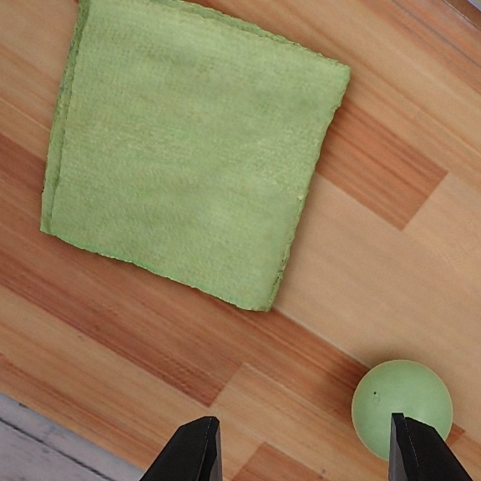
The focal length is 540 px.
- jaw tip to the green towel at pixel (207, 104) distance: 0.125 m
- the spot at pixel (284, 452) offset from the fingertips along pointing direction: 0.078 m
- distance from camera to the spot at pixel (21, 214): 0.224 m
- jaws-to-spot at pixel (286, 323) translation: 0.009 m left, 0.006 m up, 0.076 m forward
- sideways move to the spot at pixel (21, 214): 0.118 m left
- lateral gap from the jaws to the spot at pixel (284, 452): 0.010 m left
